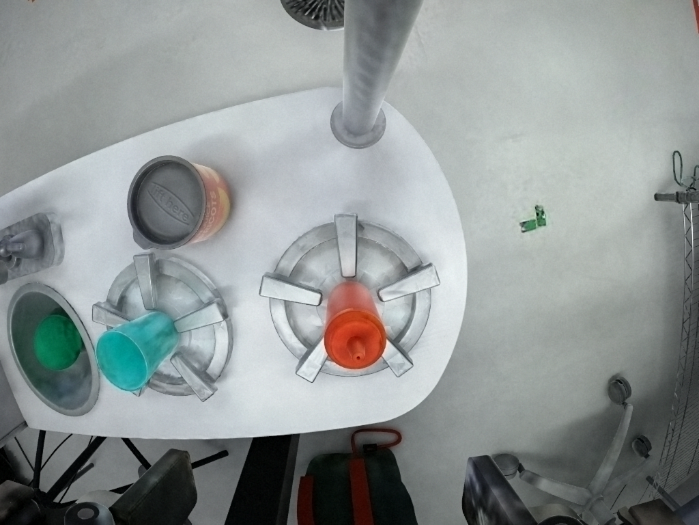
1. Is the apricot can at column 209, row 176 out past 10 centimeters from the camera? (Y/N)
Y.
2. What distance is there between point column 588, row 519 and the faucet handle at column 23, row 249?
Around 145.0 centimeters, point to point.
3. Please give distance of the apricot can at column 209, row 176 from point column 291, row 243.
8.3 centimeters
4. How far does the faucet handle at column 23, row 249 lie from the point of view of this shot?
The depth is 21.6 centimeters.
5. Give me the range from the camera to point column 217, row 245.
Estimated at 28.0 centimeters.
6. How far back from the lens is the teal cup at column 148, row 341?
About 22.5 centimeters from the camera.
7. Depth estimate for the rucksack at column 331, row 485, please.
It's about 67.3 centimeters away.
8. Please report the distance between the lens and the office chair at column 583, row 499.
71.2 centimeters, roughly.
